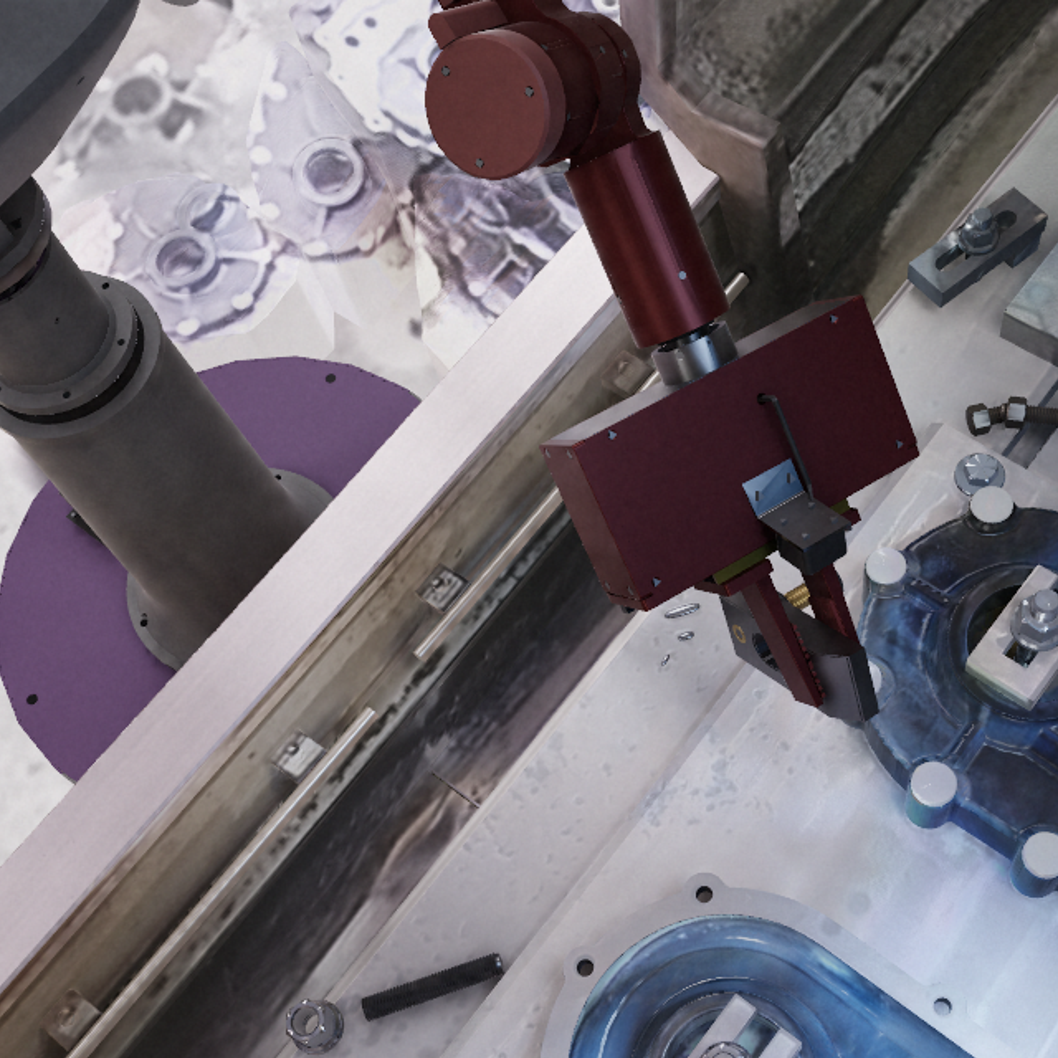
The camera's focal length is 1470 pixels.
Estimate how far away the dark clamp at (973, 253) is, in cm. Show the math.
True size ≈ 9.9 cm
Edges: (922, 292), (1037, 206)
Size in the image = √((1037 - 922)² + (292 - 206)²) = 144 px
Distance = focal length · true size / size in the image = 1470 · 9.9 / 144 = 101.1 cm
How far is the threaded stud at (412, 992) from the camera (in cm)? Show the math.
True size ≈ 8.6 cm
Edges: (363, 1010), (502, 962)
Size in the image = √((502 - 363)² + (1010 - 962)²) = 147 px
Distance = focal length · true size / size in the image = 1470 · 8.6 / 147 = 86.0 cm
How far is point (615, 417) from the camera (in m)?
0.657
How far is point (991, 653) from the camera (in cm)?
81.6
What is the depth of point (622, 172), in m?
0.630
